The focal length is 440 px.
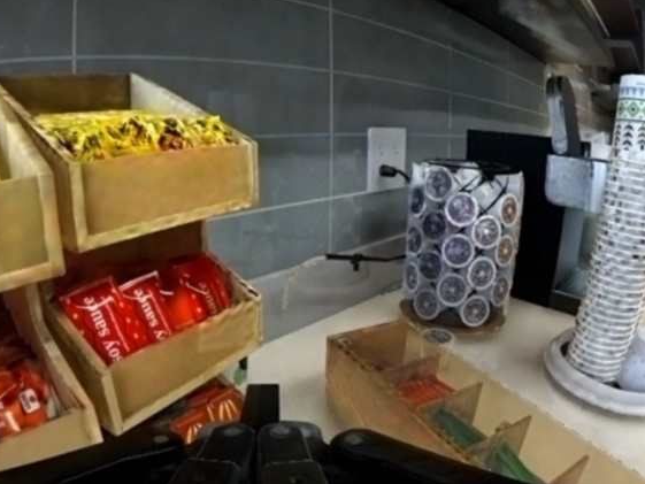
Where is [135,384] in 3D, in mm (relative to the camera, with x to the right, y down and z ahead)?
(-124, 96, 265)

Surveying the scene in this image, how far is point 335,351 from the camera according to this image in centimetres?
46.9

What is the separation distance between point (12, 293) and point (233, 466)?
26.7 centimetres

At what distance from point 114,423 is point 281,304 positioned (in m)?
0.42

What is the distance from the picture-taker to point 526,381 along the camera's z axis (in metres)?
0.55

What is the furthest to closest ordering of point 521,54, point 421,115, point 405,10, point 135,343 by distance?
point 521,54
point 421,115
point 405,10
point 135,343

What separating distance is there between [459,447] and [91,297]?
0.29 meters

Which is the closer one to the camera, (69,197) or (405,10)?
(69,197)

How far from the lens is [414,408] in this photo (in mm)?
356

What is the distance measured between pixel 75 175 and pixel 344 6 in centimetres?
59.8

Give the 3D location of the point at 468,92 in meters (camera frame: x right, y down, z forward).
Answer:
(0.371, -0.372, 1.023)

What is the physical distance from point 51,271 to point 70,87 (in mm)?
237

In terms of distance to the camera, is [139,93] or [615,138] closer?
[139,93]

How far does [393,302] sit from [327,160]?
303 mm

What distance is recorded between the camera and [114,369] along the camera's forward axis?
0.25 m

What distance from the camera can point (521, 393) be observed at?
525mm

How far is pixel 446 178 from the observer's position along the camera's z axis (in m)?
0.62

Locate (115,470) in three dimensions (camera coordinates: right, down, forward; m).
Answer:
(-0.046, 0.052, 0.082)

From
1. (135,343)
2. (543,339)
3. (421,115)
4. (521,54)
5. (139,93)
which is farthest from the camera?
(521,54)

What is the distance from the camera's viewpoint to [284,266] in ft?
2.21

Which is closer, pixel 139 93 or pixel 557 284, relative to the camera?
pixel 139 93

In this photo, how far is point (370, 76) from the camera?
73.6cm

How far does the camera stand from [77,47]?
384mm
